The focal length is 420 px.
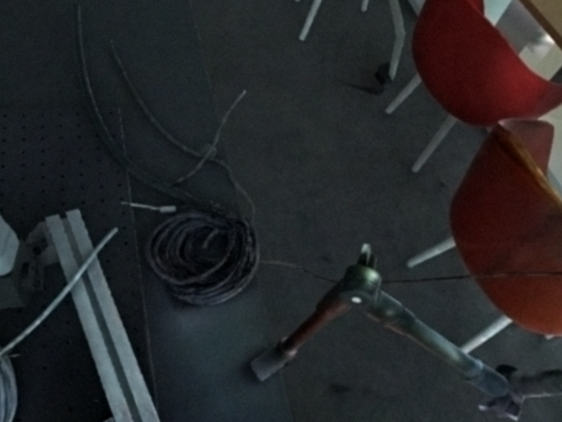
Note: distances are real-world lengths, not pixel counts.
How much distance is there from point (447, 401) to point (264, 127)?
4.419 feet

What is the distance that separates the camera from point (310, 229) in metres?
1.666

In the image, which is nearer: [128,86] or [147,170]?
[147,170]

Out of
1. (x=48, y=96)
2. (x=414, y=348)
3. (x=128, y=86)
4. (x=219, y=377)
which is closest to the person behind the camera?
(x=219, y=377)

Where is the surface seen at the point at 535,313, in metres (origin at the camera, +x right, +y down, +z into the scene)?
(0.642, 0.260, 1.019)

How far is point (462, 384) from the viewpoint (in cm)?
140.8

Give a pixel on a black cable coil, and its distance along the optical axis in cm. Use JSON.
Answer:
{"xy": [219, 283], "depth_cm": 55.2}

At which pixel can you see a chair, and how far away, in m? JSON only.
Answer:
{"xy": [514, 185], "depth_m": 0.961}

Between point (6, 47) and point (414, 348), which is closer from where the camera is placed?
point (6, 47)

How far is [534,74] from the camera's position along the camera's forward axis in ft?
4.339

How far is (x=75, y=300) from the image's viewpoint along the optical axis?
48.6 centimetres

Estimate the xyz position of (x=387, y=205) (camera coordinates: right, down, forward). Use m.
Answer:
(0.471, -0.022, 1.827)

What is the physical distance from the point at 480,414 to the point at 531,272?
3.963 feet

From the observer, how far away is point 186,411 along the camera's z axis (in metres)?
0.485

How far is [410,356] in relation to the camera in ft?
4.701

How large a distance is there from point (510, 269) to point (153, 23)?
1004 millimetres

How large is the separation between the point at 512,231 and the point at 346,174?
0.955 m

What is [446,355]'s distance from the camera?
0.390m

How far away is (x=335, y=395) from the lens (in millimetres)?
1303
